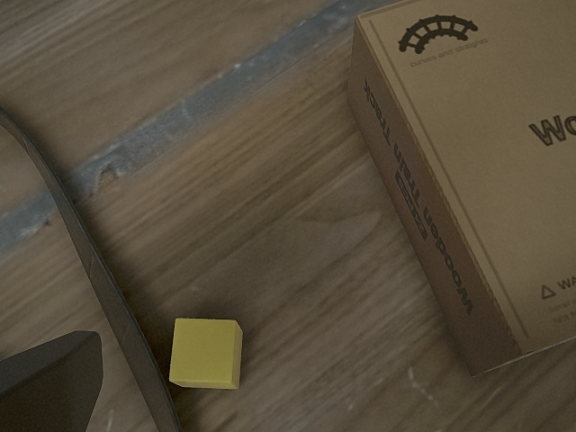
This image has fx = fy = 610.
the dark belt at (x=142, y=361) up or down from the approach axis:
down
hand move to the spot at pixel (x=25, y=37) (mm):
left 163 / up 59 / forward 248
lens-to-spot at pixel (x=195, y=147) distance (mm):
307
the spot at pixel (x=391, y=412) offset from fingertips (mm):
right 29 / down 95 / forward 132
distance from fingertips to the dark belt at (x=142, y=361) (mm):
166
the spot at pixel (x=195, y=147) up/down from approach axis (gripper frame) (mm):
up 5
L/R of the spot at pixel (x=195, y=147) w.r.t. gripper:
left
